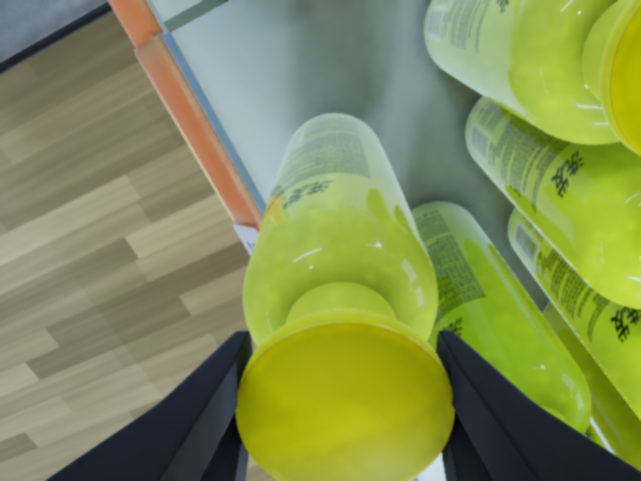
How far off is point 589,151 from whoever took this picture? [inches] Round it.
That's 7 in.
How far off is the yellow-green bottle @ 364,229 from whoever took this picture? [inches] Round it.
That's 5 in.
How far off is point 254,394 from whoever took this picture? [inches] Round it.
That's 4 in.
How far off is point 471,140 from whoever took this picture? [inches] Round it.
That's 11 in.
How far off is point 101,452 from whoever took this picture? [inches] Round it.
That's 3 in.
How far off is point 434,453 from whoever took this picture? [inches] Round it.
That's 4 in.
